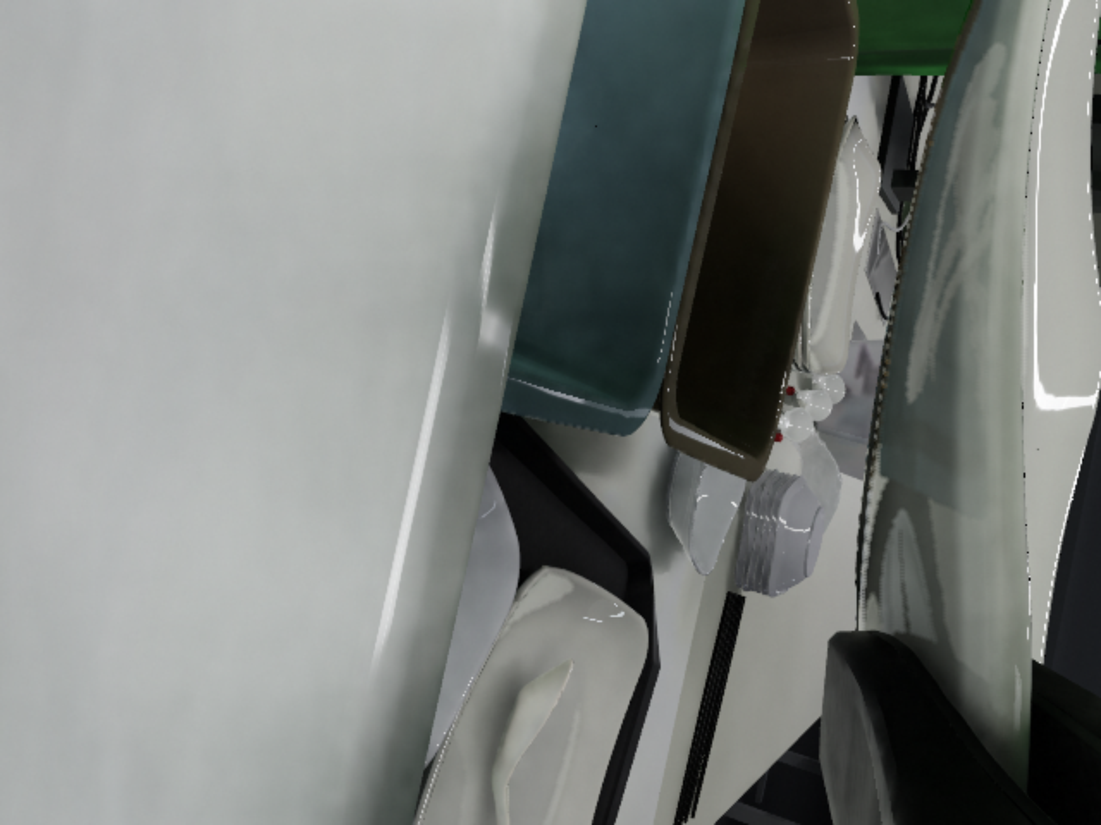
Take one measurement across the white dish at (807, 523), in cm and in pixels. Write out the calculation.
True span ≈ 11.2 cm
Edge pixels: (790, 587), (806, 480)
Span in pixels = sqrt((806 - 790)^2 + (587 - 480)^2) = 108 px
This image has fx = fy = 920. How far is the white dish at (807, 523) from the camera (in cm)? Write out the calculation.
Depth = focal length * true span / span in pixels = 920 * 11.2 / 108 = 95.4 cm
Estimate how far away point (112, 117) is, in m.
0.156
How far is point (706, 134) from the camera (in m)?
0.373
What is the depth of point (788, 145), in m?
0.598
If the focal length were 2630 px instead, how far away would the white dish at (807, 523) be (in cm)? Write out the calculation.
Depth = focal length * true span / span in pixels = 2630 * 11.2 / 108 = 272.7 cm
